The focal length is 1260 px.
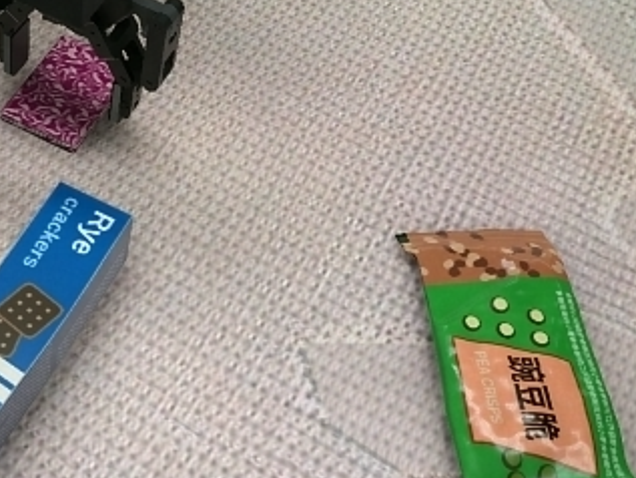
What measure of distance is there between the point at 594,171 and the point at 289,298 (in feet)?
0.833

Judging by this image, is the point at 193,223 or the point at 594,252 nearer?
the point at 193,223

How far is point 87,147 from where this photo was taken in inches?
32.09

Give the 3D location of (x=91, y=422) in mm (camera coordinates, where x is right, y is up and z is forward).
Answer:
(-127, -103, 697)

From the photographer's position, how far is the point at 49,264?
0.698 meters

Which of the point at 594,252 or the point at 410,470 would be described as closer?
the point at 410,470

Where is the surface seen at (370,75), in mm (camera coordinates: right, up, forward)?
(37, 117, 908)

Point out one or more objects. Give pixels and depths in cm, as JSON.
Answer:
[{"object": "green snack bag", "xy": [500, 290], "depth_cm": 78.1}, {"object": "pink packet", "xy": [55, 105], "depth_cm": 82.2}]

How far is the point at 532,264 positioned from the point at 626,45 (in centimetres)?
26.4

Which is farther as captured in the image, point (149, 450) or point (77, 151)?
point (77, 151)

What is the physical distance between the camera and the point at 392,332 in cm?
77.8

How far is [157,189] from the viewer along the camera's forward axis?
31.74 inches

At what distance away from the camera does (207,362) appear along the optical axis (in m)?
0.737

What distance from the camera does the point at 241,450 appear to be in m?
0.707

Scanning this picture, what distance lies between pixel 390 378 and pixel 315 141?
18.6 cm

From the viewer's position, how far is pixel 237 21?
3.001 ft

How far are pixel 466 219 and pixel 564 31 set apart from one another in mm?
217

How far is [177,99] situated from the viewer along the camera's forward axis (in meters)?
0.857
